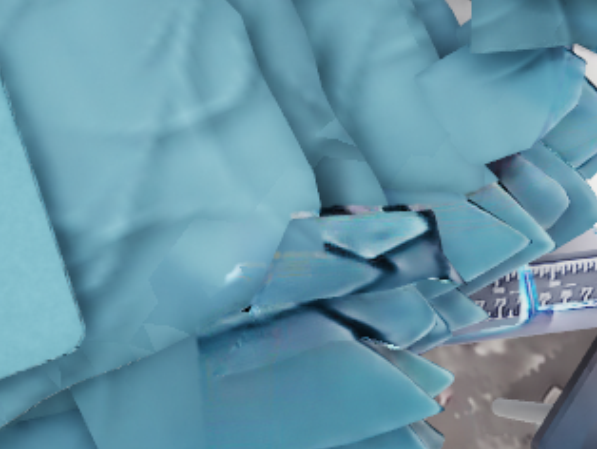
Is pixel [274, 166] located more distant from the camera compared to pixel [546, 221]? No
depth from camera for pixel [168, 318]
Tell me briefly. The range from the camera to pixel [168, 318] is 12.7 inches.
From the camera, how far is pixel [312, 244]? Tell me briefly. From the viewpoint of this photo, pixel [312, 244] is 12.6 inches away.
